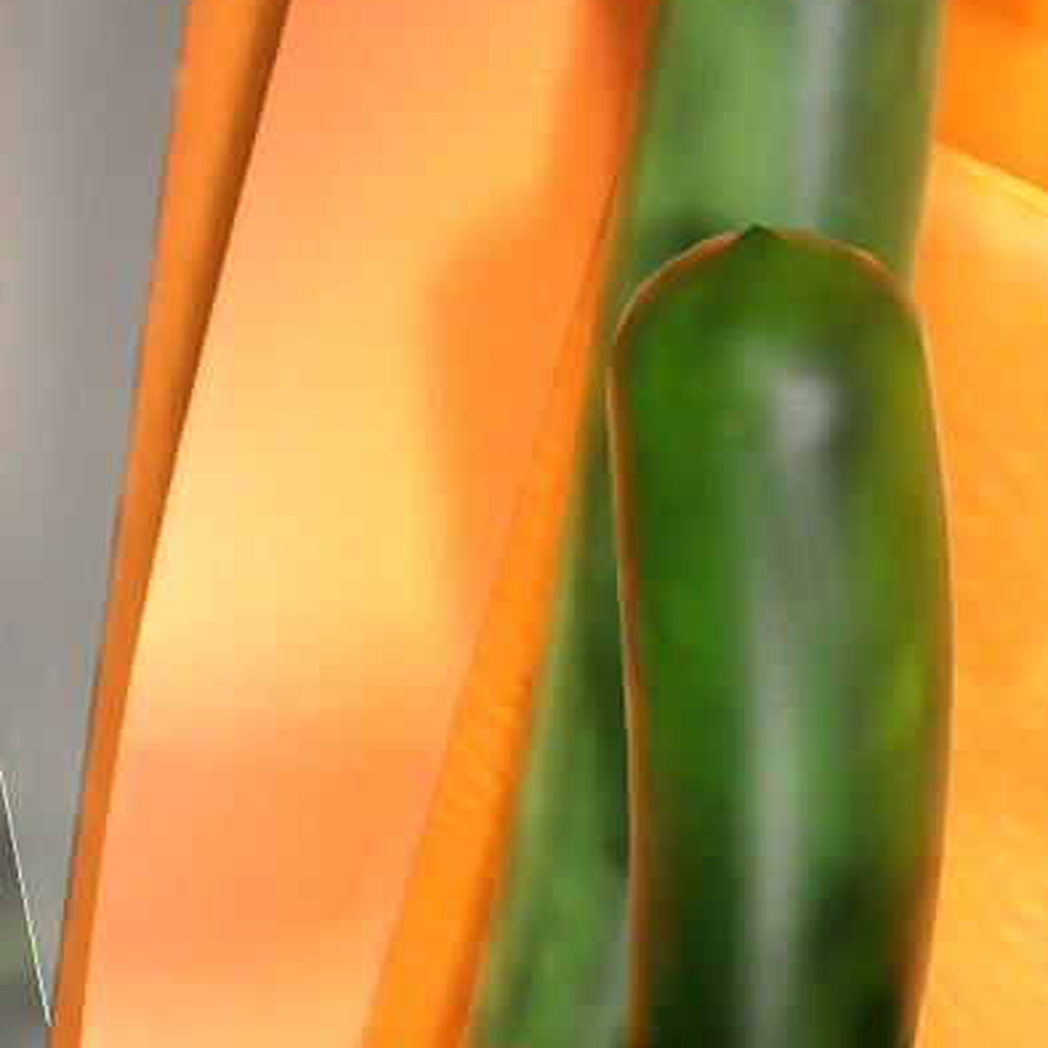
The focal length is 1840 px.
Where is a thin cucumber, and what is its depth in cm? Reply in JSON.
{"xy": [748, 1036], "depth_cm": 12.7}
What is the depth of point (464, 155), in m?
0.145
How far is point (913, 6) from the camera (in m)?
0.117
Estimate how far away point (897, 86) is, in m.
0.119
